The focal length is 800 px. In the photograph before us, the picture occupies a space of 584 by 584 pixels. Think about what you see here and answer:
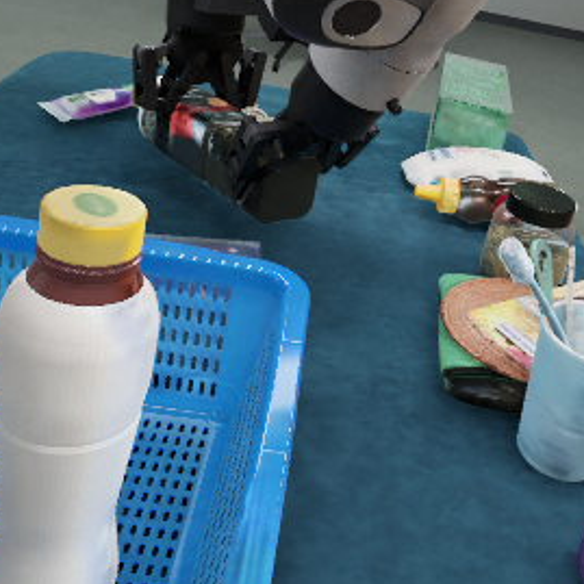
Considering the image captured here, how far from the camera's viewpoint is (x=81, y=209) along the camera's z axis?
1.078 feet

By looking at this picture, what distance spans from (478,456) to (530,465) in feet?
0.124

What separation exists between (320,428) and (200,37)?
0.407 meters

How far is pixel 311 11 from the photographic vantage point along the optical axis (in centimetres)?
47.1

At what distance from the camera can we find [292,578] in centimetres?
47.1

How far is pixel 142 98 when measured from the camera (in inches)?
30.55

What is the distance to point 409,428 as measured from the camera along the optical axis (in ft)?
1.919

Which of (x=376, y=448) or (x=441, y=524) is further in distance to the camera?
(x=376, y=448)

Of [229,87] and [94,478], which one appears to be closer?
[94,478]

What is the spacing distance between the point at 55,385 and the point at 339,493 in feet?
0.792

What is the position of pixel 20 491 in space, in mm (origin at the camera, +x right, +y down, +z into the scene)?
(-109, 80, 371)

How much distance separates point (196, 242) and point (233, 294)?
6.46 inches

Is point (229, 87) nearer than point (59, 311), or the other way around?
point (59, 311)

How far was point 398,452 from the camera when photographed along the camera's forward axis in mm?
563

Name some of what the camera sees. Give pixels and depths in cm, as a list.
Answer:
- light blue cup [556, 426]: 53.4 cm
- white bottle [57, 422]: 34.7 cm
- green cloth [467, 374]: 61.0 cm

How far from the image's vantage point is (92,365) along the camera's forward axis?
1.104 ft

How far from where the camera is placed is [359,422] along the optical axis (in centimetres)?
58.5

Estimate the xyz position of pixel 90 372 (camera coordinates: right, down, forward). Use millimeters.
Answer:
(-76, 29, 338)
